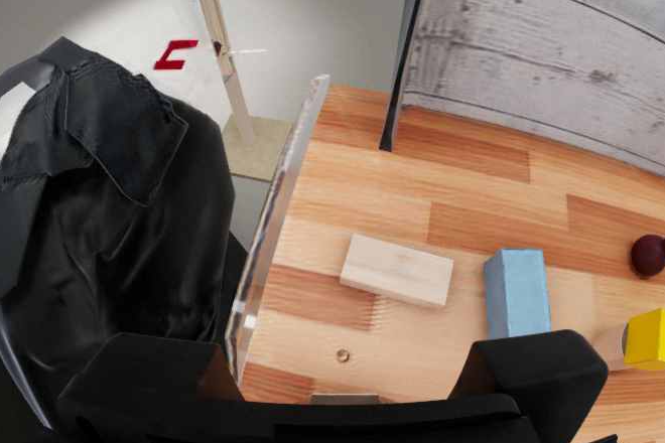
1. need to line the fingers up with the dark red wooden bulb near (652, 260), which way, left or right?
right
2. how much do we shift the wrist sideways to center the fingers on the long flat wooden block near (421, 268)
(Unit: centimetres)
4.4 centimetres to the right
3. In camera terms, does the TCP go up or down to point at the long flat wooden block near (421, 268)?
up
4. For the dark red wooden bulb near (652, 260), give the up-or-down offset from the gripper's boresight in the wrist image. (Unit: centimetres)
3.0 centimetres up
